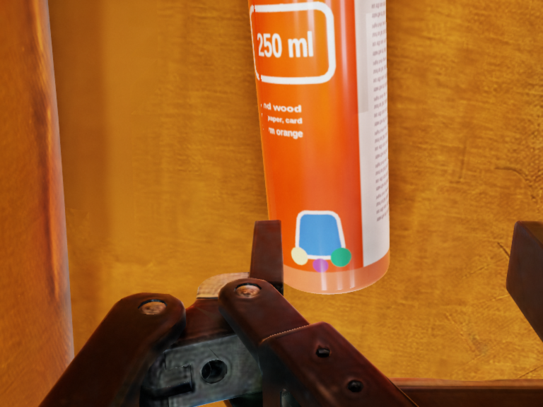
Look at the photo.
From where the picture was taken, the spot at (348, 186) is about 8.5 inches away.
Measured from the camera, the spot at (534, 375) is 11.7 inches away.
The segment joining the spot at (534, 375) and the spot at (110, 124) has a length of 9.3 inches.
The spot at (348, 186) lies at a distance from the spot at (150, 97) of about 4.0 inches.
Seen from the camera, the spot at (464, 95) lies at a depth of 9.8 inches.
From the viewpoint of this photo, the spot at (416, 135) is 10.1 inches away.
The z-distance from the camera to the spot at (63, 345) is 10.3 inches.
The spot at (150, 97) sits 10.3 inches from the camera.
